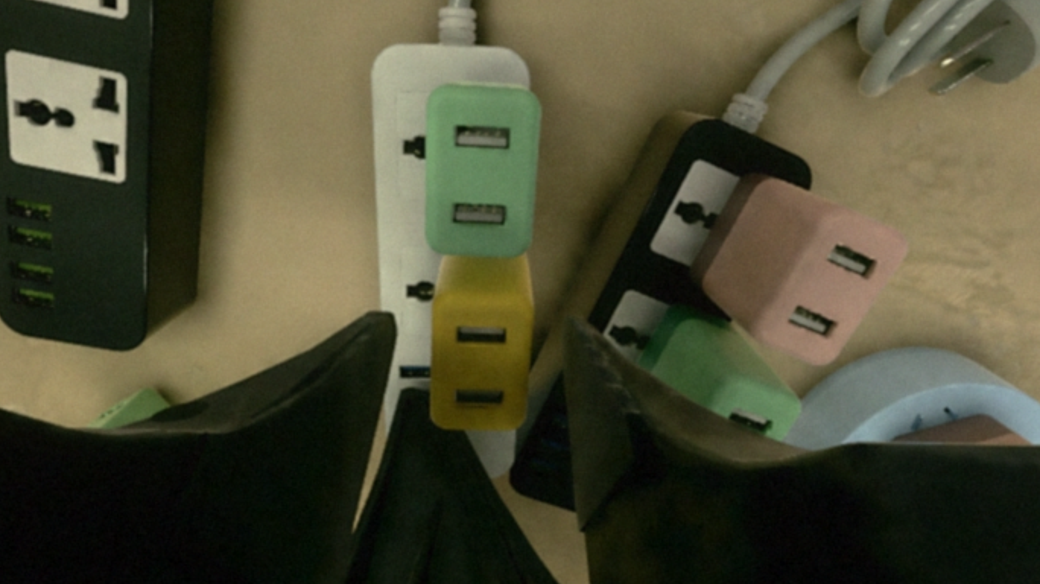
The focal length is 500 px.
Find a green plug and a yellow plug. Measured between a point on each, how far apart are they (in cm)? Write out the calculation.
Green plug: at (500, 136), depth ≈ 11.6 cm
Yellow plug: at (479, 345), depth ≈ 12.6 cm
Offset across the image ≈ 5.2 cm
Depth offset = 12.6 − 11.6 = 1.0 cm
Total distance = √(offset across the image² + depth offset²) = √(5.2² + 1.0²) = 5.3 cm
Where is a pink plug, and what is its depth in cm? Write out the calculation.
Location: (811, 303)
Opposite edges: (753, 338), (830, 200)
Size in the image = √((830 − 753)² + (338 − 200)²) = 158 px
True size ≈ 3.9 cm
Distance = focal length × true size / size in the image = 500 × 3.9 / 158 = 12.3 cm
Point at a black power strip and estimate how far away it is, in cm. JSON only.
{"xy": [102, 31], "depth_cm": 14.5}
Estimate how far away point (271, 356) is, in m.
0.210
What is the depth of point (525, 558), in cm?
15.4
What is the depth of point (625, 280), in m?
0.172
